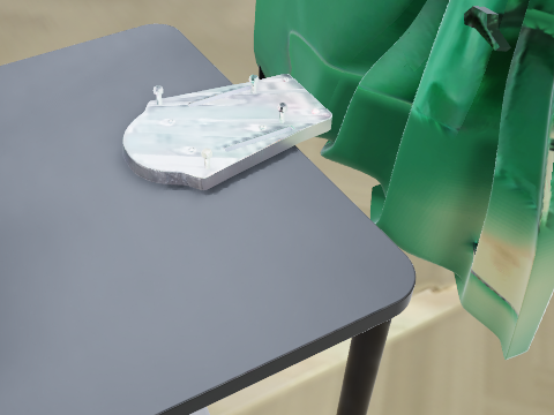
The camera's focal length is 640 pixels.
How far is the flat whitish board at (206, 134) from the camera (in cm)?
85.1
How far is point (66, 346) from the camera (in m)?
0.646
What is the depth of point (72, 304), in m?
0.684
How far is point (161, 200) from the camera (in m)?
0.794
